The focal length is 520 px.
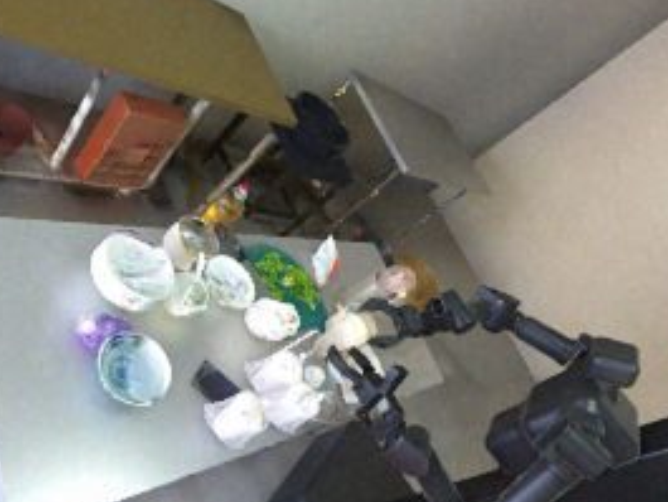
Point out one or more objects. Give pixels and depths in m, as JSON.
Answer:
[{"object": "white bowl", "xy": [235, 268], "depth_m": 1.340}, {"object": "bagged white cup", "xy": [250, 407], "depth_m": 0.996}]

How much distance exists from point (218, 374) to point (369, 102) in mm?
2252

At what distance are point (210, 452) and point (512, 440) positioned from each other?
3.078 feet

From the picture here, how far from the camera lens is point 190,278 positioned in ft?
3.690

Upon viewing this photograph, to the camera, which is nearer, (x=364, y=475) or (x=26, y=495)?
(x=26, y=495)

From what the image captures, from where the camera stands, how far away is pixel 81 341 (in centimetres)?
93.6

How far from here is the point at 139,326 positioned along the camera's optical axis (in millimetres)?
1055

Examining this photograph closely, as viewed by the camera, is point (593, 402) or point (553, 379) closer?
point (593, 402)

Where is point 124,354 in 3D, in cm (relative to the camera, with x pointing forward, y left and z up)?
(97.1, 41.3, -20.3)

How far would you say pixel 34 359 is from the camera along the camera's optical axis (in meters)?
0.848

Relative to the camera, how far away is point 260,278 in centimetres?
142.5

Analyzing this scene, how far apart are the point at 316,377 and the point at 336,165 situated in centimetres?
163.7

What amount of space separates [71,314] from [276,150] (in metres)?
2.268

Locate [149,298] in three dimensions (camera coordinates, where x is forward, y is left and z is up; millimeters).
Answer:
(994, 366, -94)

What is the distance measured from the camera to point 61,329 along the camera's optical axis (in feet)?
3.015

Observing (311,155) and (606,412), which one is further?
(311,155)

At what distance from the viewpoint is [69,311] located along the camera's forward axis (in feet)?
3.121

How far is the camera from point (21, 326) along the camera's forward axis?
2.834 feet
